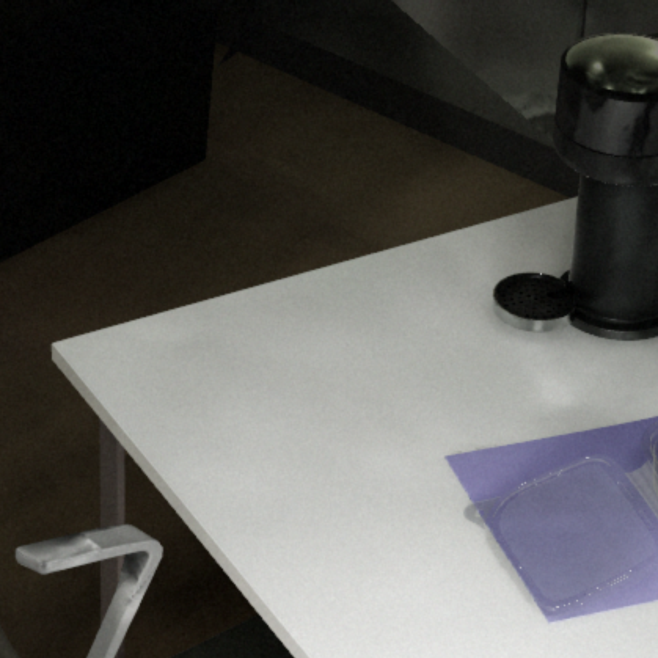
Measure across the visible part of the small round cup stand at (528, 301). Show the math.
Actual size ≈ 8.9 cm
Edge pixels: (493, 296), (577, 308)
Apparent size = √((577 − 493)² + (308 − 296)²) = 85 px
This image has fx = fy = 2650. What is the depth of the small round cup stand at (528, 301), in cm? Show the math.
Distance from the camera = focal length × actual size / apparent size = 2650 × 8.9 / 85 = 277.5 cm
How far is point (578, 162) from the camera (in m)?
2.67
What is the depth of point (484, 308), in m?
2.82
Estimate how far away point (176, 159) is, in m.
4.29
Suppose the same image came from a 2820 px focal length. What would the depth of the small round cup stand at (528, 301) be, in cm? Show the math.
Distance from the camera = focal length × actual size / apparent size = 2820 × 8.9 / 85 = 295.3 cm
